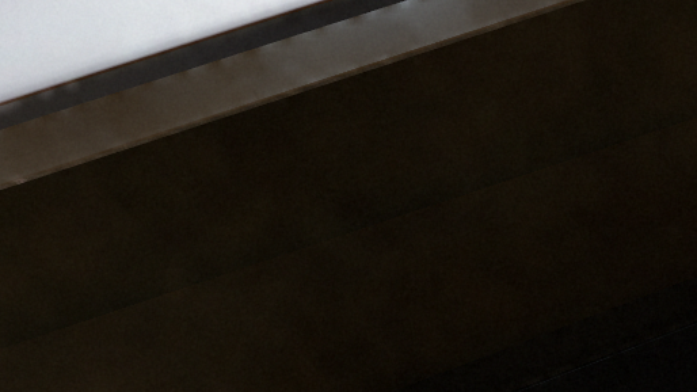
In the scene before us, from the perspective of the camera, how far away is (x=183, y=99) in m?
0.963

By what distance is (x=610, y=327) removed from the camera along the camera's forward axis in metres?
1.096

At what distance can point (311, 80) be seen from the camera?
0.966 meters

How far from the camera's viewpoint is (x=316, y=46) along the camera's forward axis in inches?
38.06

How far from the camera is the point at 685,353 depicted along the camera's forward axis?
3.230ft

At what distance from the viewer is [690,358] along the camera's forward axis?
0.985m

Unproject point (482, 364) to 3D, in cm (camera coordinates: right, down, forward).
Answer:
(14.4, 18.1, 115.2)

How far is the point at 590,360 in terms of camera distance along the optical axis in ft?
3.245

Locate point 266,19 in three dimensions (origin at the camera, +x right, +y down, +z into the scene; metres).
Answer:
(-0.022, -0.048, 0.296)

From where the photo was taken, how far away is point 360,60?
96.8cm

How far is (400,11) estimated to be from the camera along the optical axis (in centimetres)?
96.9

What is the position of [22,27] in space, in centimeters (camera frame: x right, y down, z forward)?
(-8.8, -4.5, 29.3)
